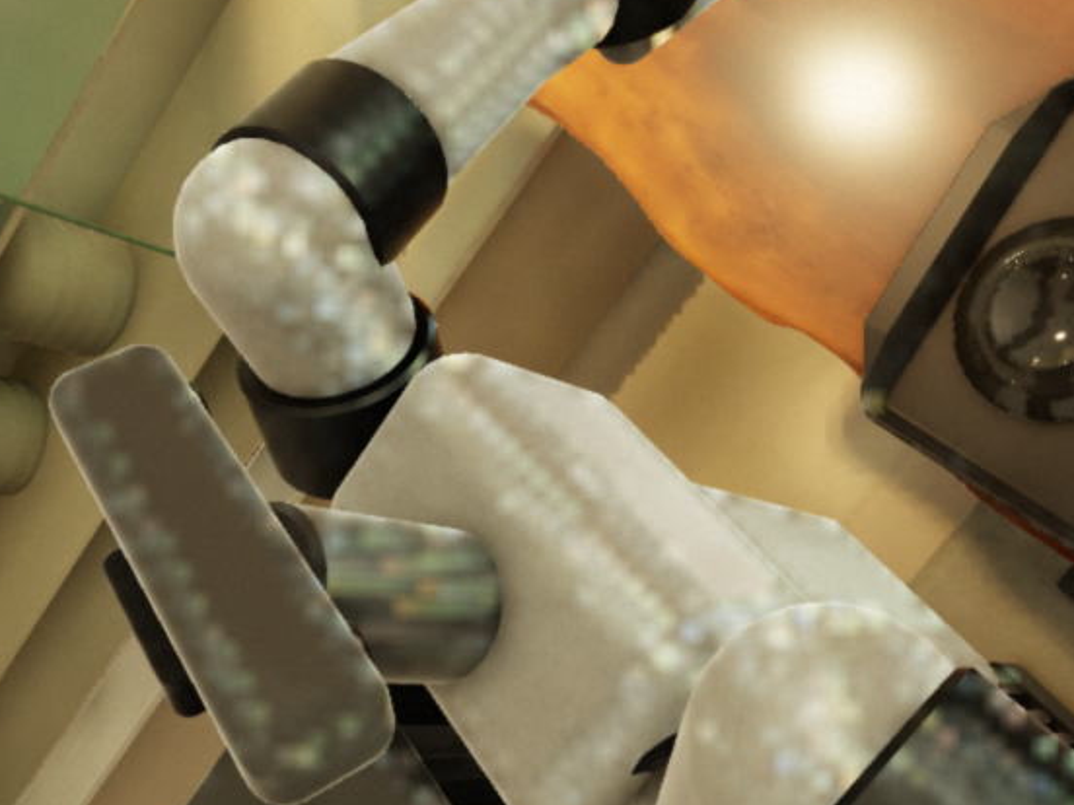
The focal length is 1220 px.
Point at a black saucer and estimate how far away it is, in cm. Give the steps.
Location: (1032, 345)
Edges: (1062, 218), (1062, 420)
Size in pixels = 420 - 218 = 202 px
True size ≈ 15.1 cm
Distance = focal length · true size / size in pixels = 1220 · 15.1 / 202 = 91.2 cm
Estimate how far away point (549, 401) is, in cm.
51.7
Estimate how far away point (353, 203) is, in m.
0.496
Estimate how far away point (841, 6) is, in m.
1.066
